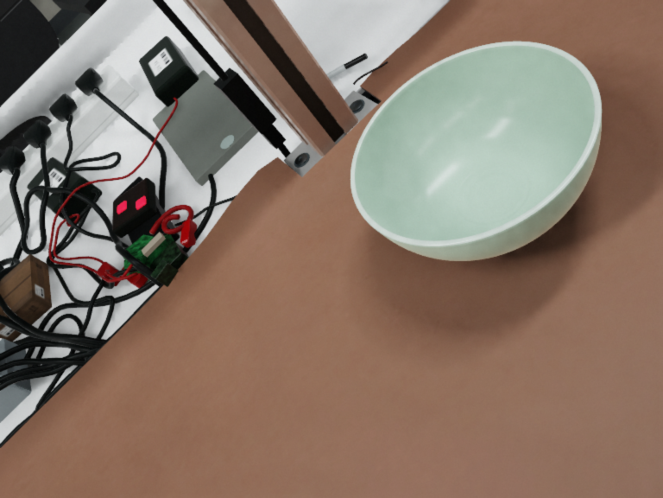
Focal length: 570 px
Please compute the straight-line distance between point [503, 103] and the green bowl located at [470, 178]. -> About 4.8 cm, straight-line.
How far is point [95, 39] from me, looking through this camera? -> I'd say 91.5 cm.
How far from point [318, 37] is point [20, 444]? -> That's roughly 44.6 cm.
Which of point [68, 388] and the green bowl located at [470, 178] is the camera farther from? -> It would be point [68, 388].
Now find how far point [634, 53] is from point [68, 388]. -> My estimate is 47.5 cm.
